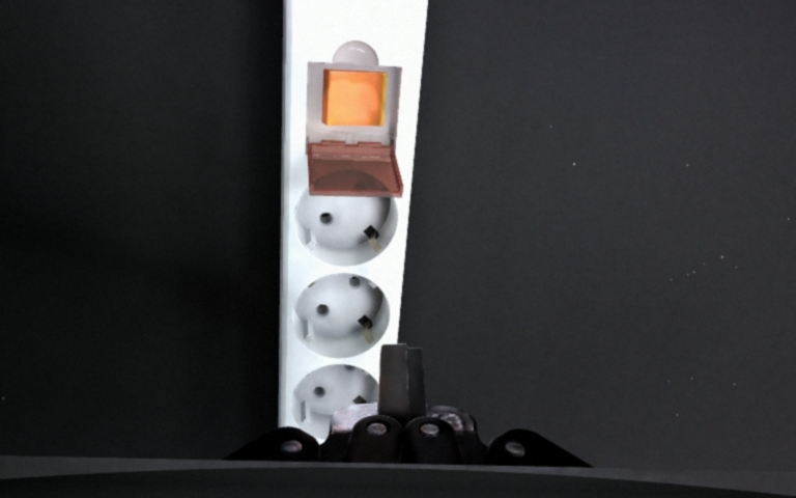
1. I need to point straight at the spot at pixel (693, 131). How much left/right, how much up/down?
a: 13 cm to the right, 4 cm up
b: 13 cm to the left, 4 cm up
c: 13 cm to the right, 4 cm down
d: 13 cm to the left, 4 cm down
a
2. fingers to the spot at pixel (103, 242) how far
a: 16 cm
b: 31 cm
a
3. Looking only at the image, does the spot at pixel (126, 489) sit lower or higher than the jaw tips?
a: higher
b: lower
b
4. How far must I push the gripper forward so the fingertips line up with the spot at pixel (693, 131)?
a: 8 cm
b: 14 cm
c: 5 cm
b
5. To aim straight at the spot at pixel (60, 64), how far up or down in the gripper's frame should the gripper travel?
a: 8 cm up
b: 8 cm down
a
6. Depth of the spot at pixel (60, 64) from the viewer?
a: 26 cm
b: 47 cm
a
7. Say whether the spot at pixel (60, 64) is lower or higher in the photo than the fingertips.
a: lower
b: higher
b
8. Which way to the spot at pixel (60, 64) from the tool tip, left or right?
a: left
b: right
a
